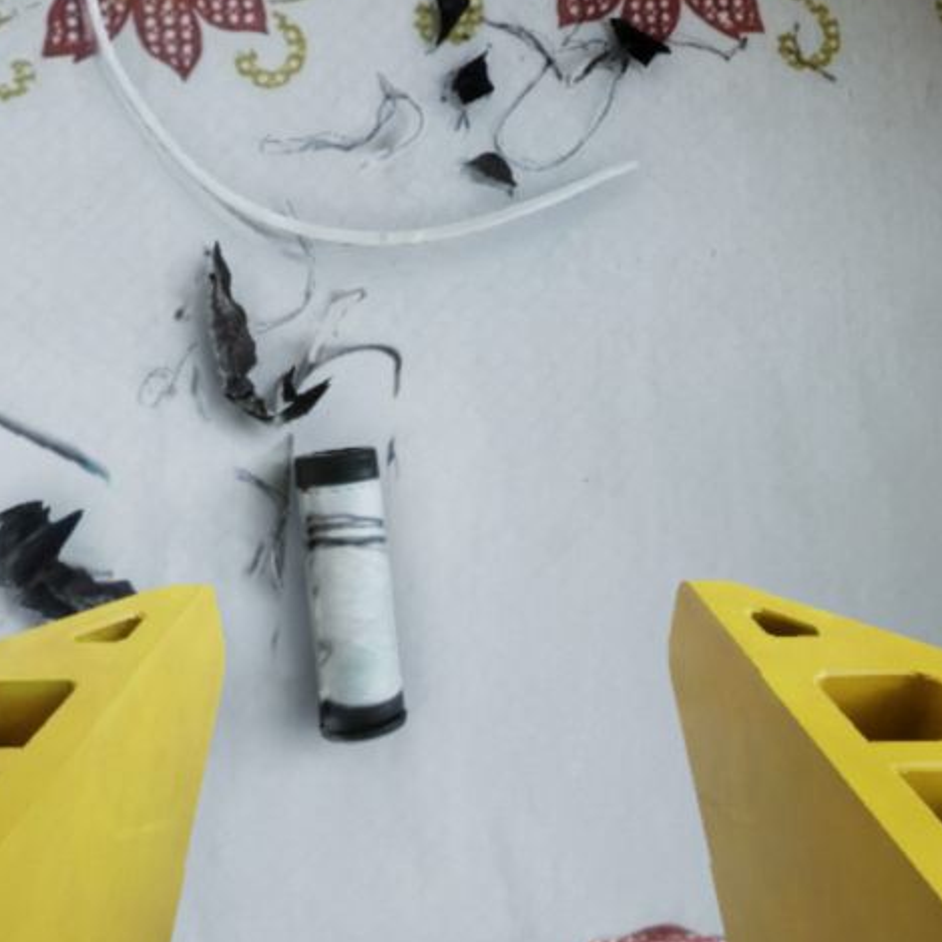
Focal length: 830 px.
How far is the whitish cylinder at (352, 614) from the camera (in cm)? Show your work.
Physical size: about 6.1 cm
Edge pixels: (336, 450), (365, 743)
Apparent size = sqrt((365 - 336)^2 + (743 - 450)^2) = 294 px
Distance from the camera = focal length * physical size / apparent size = 830 * 6.1 / 294 = 17.2 cm
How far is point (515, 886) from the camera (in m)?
0.192
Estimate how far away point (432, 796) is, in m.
0.192
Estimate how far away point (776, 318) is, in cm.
20.4
